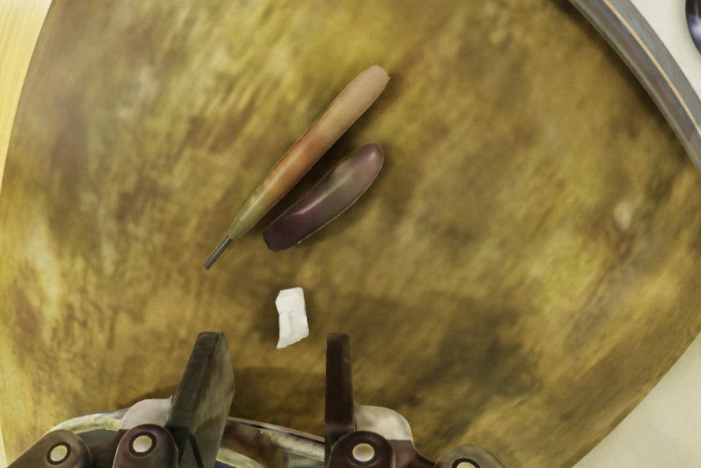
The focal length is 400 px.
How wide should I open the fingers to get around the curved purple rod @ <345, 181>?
1.2cm

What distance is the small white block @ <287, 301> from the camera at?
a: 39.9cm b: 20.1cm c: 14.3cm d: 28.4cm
c: 14.3cm

